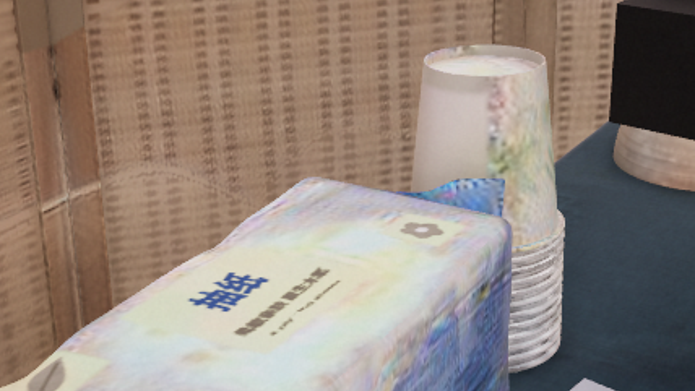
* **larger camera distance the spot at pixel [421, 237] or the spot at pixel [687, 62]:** the spot at pixel [421, 237]
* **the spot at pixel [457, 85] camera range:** 0.5 metres
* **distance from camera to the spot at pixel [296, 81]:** 1.3 metres
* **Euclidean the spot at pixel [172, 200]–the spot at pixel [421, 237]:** 0.8 metres
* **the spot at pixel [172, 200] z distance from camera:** 1.3 metres
